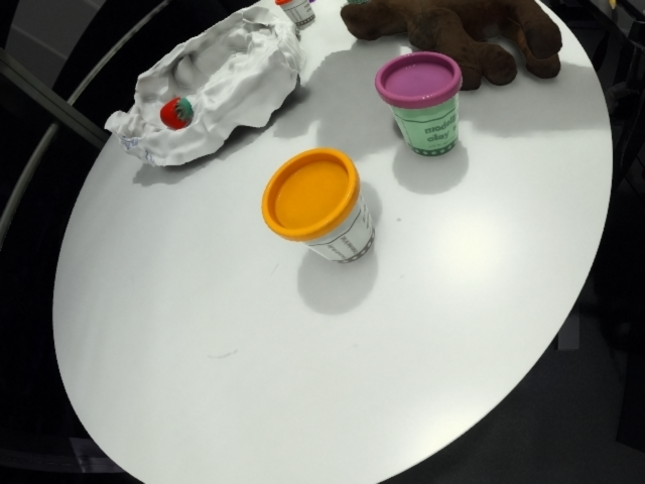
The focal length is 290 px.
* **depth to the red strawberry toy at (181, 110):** 344 mm
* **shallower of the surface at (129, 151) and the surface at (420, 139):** The surface at (420, 139)
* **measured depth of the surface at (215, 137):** 272 mm
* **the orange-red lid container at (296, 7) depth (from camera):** 342 mm
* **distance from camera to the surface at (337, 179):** 140 mm
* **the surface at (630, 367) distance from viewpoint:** 433 mm
